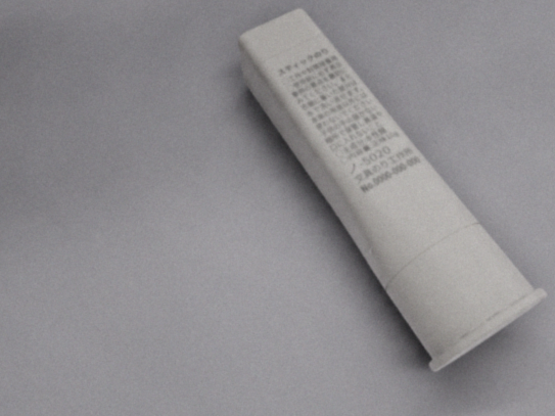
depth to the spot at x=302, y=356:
4.7 inches
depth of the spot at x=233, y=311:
4.9 inches
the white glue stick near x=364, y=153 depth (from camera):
4.5 inches
